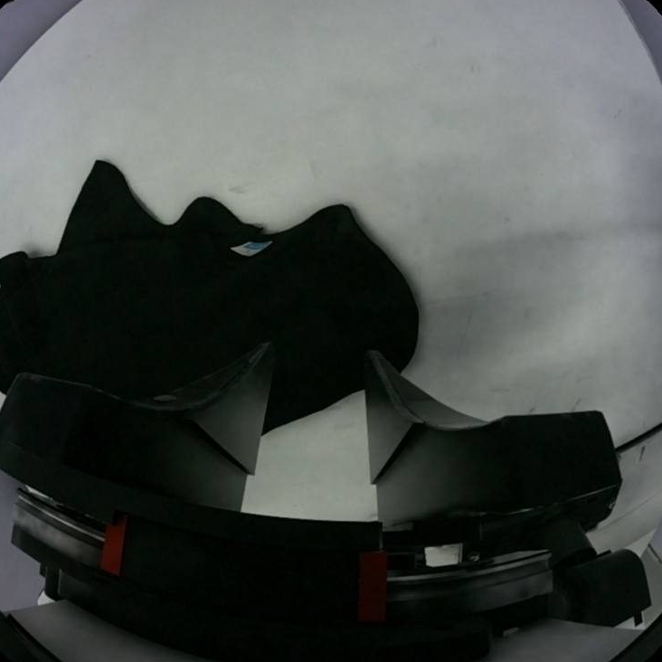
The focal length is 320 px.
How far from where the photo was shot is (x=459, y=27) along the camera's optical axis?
15.6cm

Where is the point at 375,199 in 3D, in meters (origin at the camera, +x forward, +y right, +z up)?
(0.203, 0.031, 0.090)

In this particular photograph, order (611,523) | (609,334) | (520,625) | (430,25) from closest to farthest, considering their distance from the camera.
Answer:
(520,625) → (430,25) → (609,334) → (611,523)

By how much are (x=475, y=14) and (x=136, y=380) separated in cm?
43.9

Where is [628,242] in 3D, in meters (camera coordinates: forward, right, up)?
(0.185, 0.265, 0.078)

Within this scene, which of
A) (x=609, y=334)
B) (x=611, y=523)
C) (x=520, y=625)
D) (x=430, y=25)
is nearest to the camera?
(x=520, y=625)

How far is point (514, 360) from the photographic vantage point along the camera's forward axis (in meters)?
0.222

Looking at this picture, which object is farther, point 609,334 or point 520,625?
point 609,334

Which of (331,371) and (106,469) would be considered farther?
(331,371)

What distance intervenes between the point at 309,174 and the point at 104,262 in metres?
0.188

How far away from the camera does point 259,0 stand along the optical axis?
161 mm

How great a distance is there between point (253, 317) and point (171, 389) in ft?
0.343

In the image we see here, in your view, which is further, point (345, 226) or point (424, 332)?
point (424, 332)

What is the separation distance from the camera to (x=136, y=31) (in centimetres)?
17.0

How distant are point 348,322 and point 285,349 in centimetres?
5.0

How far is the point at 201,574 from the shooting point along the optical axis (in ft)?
0.077

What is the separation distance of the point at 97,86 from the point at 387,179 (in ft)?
1.019

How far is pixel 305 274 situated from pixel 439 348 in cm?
11.1

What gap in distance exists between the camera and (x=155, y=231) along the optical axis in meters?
0.219

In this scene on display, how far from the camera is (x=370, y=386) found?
0.128 m

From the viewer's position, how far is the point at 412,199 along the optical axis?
7.91 inches

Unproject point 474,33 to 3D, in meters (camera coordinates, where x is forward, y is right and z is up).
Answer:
(0.156, 0.118, 0.243)

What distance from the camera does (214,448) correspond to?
0.082m
